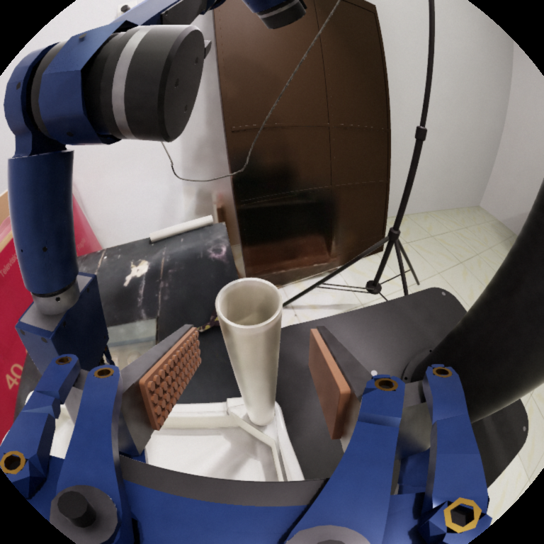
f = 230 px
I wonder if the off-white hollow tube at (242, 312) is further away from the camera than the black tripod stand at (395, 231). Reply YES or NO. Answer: NO
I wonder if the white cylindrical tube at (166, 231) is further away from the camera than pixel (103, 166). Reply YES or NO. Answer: NO
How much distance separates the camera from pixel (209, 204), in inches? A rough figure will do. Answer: It's 42 in away.
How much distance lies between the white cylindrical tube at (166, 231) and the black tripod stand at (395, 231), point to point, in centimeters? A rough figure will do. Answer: Straight line: 70 cm.
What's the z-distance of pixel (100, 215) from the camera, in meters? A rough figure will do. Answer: Around 0.87 m.
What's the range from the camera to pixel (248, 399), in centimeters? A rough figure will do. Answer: 14 cm, roughly.
